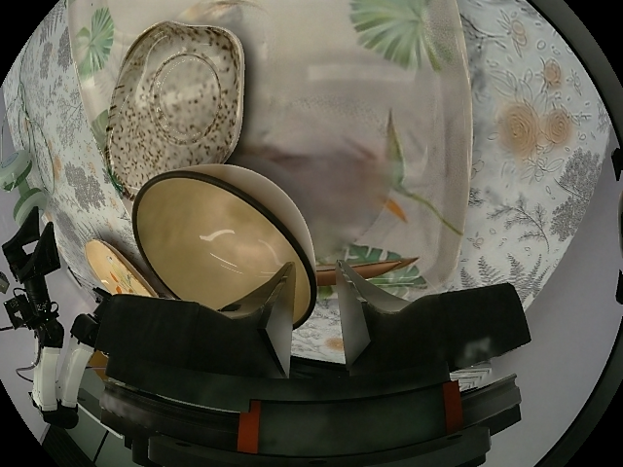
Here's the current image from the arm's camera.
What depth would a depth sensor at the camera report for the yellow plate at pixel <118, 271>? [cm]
I'd say 31.2 cm.
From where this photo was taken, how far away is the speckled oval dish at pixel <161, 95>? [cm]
About 13.0 cm from the camera.
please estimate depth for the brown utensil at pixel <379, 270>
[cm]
Depth: 18.8 cm.
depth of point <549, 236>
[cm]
Estimated at 13.6 cm.
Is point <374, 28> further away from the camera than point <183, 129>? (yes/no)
No
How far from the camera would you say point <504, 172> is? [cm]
Around 12.4 cm.
